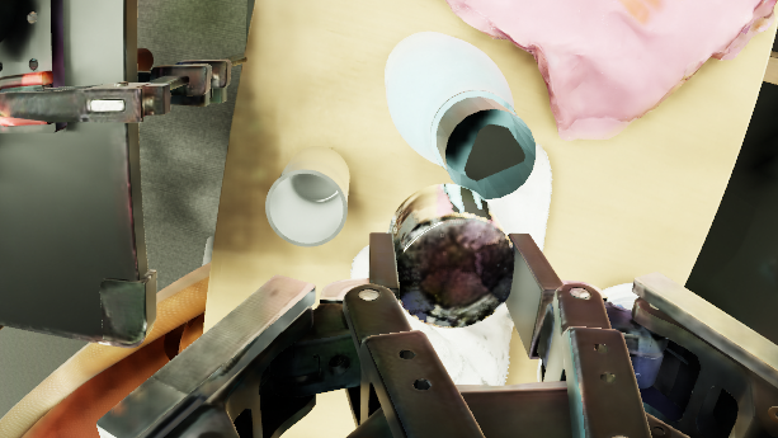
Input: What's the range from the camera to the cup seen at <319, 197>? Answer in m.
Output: 0.467 m
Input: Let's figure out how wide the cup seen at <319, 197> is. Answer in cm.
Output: 5.5 cm
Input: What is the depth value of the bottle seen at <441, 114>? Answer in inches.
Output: 8.3 in
